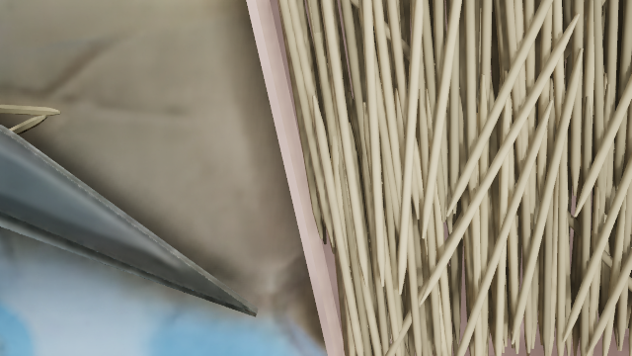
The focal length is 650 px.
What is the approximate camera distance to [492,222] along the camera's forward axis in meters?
0.13

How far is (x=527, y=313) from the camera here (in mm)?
131

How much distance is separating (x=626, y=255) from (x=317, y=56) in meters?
0.07

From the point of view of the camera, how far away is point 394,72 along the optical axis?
0.12 metres

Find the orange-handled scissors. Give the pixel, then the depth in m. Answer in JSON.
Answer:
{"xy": [39, 209], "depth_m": 0.128}

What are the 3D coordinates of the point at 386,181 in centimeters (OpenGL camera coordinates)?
(1.3, -0.1, -12.0)

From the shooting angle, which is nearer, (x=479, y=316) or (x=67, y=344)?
(x=479, y=316)

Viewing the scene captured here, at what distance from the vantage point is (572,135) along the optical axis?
0.12 metres

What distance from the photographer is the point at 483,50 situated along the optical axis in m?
0.11

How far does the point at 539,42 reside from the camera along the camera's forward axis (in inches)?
4.40

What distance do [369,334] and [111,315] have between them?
0.06 m

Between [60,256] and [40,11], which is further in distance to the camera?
[60,256]

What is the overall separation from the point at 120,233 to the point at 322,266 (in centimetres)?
4.1

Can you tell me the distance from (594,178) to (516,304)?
3.0cm

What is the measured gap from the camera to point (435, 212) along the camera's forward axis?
4.82 inches

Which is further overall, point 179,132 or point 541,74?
point 179,132

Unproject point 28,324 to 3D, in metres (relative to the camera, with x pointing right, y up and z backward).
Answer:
(-0.067, -0.034, -0.151)

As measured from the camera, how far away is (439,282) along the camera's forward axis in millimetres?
130
